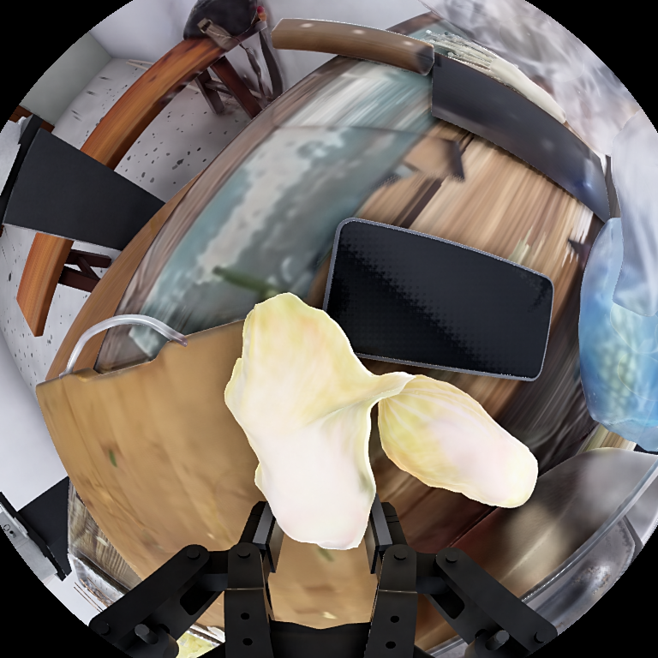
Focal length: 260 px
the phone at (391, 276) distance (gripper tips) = 4.8 inches
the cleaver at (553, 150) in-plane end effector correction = 7.3 inches right and 9.2 inches up
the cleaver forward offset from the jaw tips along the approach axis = 1.3 inches
